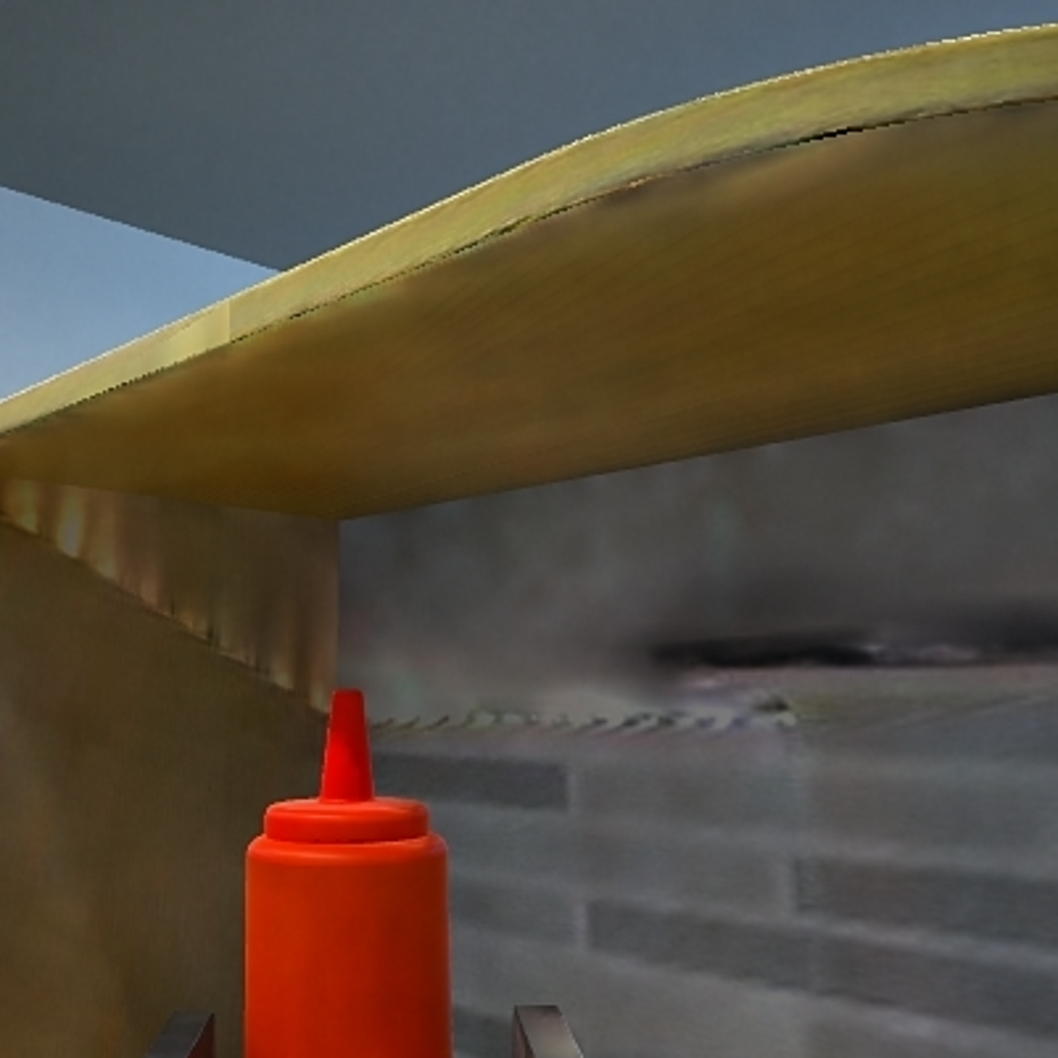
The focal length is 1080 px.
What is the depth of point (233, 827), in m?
0.313
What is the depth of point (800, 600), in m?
0.242
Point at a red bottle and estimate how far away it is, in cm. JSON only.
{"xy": [352, 988], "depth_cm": 16.3}
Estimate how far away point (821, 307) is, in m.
0.161
